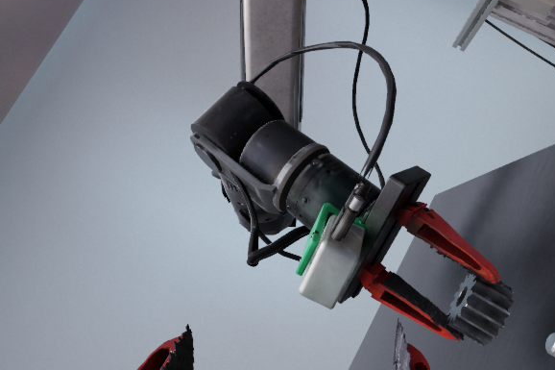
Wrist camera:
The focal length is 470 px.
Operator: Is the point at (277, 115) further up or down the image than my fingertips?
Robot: up
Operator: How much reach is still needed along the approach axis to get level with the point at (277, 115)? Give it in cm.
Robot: around 27.0cm
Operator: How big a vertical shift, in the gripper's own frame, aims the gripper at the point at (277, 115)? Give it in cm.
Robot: 4.4cm up
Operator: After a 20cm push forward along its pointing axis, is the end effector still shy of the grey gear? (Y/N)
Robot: N
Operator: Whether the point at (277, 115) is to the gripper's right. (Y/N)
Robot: N
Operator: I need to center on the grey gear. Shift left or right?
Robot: right
